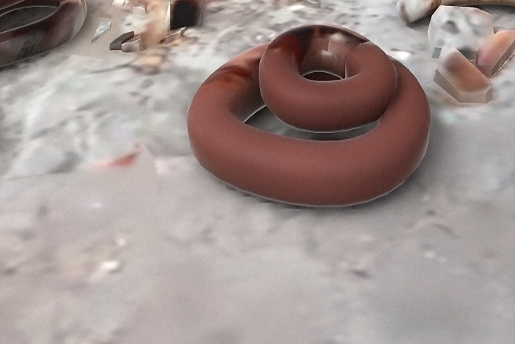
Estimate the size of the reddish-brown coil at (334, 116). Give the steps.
Real span ≈ 4.6 cm
Edge pixels: (190, 101), (429, 127)
Apparent span = √((429 − 190)² + (127 − 101)²) = 240 px
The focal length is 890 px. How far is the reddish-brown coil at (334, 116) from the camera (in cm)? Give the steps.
Distance from the camera = focal length × real span / apparent span = 890 × 4.6 / 240 = 17.1 cm
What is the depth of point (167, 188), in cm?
17.3
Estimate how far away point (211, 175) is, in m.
0.175
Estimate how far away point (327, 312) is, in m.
0.149
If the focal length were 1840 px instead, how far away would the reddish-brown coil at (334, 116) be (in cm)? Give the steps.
Distance from the camera = focal length × real span / apparent span = 1840 × 4.6 / 240 = 35.3 cm
